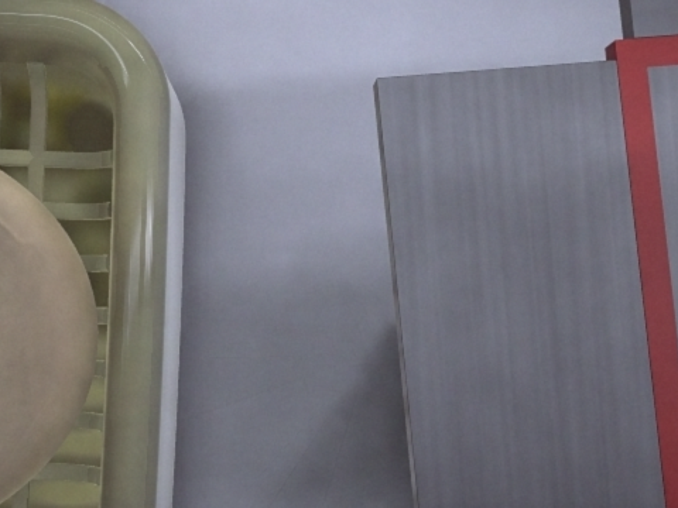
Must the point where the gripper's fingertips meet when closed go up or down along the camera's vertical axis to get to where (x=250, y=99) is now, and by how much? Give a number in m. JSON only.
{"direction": "up", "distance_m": 0.045}

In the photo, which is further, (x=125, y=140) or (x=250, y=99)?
(x=250, y=99)

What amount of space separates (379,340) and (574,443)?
0.380 feet

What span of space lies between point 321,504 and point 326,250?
52 millimetres

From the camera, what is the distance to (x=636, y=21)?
103 mm

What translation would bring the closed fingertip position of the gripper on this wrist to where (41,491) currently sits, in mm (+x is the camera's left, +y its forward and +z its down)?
(-16, 40, 34)

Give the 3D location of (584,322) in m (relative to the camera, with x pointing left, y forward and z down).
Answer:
(-0.024, 0.101, 0.007)

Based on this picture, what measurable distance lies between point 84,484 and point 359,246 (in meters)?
0.07

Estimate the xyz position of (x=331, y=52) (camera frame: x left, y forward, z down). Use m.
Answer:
(0.002, 0.218, -0.042)

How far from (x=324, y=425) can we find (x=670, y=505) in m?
0.12

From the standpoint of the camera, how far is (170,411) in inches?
7.75

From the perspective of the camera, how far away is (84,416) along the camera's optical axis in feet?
0.62

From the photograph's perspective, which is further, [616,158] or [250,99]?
[250,99]

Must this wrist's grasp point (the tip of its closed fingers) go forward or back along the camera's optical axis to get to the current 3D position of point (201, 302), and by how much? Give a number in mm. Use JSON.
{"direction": "forward", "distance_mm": 47}

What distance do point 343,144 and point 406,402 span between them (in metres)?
0.12

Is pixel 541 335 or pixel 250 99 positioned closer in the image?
pixel 541 335

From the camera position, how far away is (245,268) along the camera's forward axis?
0.700 feet

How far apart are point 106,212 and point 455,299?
105mm

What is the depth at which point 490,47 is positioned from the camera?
221mm

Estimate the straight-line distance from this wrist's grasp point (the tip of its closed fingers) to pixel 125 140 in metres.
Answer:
0.05

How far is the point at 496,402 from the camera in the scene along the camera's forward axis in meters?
0.10

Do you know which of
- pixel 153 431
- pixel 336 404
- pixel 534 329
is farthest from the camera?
pixel 336 404

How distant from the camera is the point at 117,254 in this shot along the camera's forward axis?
17.8 centimetres

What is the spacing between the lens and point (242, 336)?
21.2cm

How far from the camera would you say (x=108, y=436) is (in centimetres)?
17.7

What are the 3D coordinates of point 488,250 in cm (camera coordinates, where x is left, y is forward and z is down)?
(-1.4, 10.0, 0.0)

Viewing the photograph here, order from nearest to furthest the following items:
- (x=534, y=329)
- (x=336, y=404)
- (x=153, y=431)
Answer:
(x=534, y=329)
(x=153, y=431)
(x=336, y=404)
